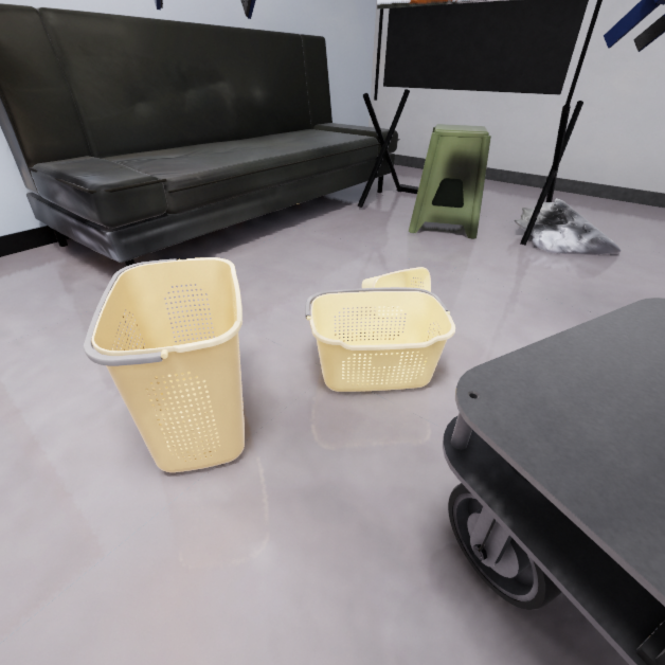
The Euclidean distance from the large cream basket at 180,398 to the grey-white bag at 574,234 measures 70.8in.
The camera sees the grey-white bag at 574,234 at a depth of 68.0in.
Seen from the camera, the medium cream basket at 361,363 lies at a depth of 35.4in.
The depth of the green stool at 456,182 exceeds that of the point at 29,587 by 46.4in.
The range from the camera to the large cream basket at 180,398 is 25.2in.
Ranking the point at 565,59 and the point at 471,373 by depth, the farther comes out as the point at 565,59.
